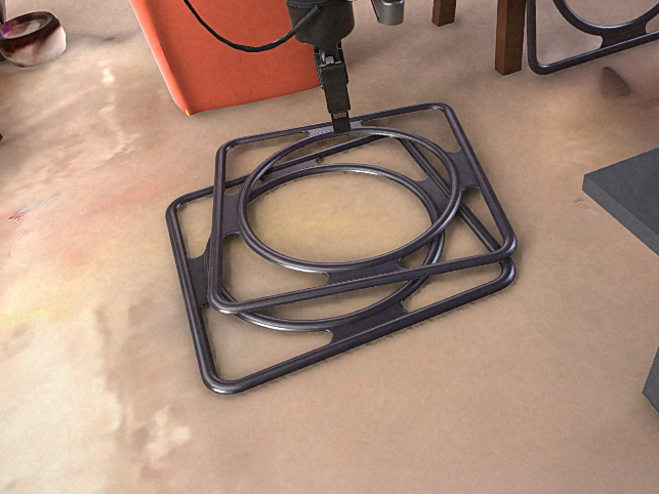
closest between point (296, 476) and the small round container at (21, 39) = point (296, 476)
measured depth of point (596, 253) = 60 cm
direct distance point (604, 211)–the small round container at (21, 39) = 106 cm
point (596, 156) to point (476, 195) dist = 16 cm
